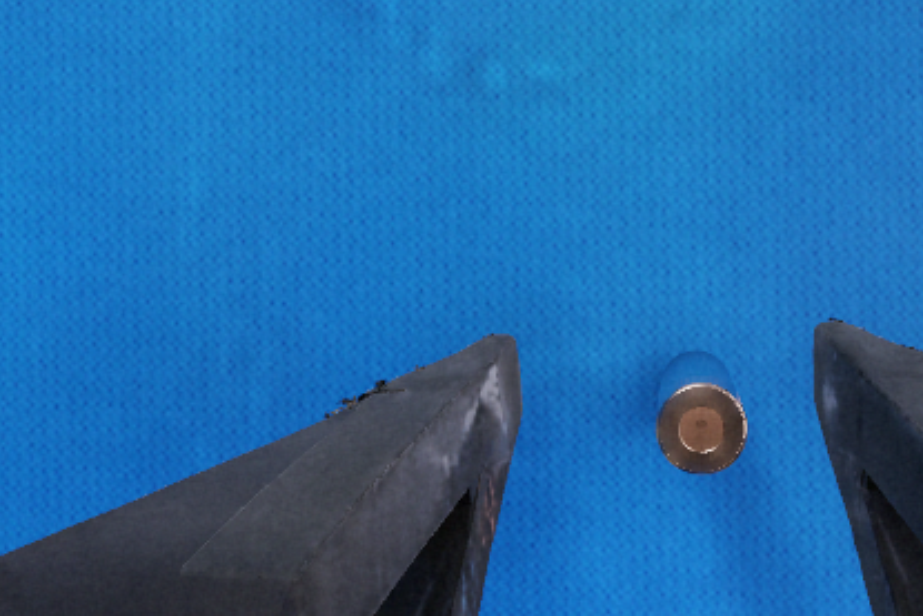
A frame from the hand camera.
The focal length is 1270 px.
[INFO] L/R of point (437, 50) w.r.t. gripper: left
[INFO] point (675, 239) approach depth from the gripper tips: 2 in
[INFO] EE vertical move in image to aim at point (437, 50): up
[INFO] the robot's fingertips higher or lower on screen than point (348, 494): higher
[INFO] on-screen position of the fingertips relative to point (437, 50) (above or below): below
